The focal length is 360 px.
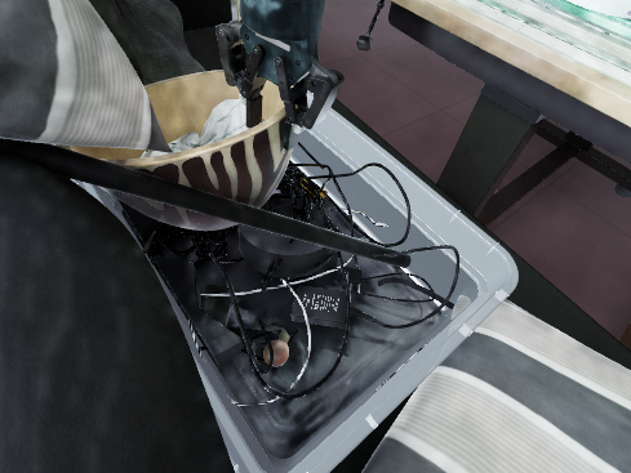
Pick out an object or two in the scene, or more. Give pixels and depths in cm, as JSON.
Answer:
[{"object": "black cables", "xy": [210, 309], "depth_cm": 51.8}, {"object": "black rod", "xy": [143, 190], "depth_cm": 35.4}]

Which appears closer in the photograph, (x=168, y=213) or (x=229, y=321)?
(x=168, y=213)

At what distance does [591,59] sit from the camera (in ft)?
1.52

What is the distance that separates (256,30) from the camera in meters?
0.30

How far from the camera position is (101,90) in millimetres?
310

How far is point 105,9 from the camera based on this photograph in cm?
60.4

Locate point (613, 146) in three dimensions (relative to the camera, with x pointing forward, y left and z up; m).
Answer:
(0.499, -0.434, 0.131)

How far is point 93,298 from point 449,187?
0.70 meters

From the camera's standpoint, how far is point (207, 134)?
1.802 ft

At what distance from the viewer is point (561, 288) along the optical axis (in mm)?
1143

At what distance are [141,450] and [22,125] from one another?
0.24 m

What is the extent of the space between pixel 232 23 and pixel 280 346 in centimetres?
37.4

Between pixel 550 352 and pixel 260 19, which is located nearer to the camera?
pixel 260 19

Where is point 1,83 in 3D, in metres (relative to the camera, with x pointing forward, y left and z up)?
(0.242, 0.205, 0.101)

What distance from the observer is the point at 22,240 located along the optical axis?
238 millimetres

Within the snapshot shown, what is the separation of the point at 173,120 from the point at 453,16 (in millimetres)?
476

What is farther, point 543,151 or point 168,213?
point 543,151

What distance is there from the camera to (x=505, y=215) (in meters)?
1.32
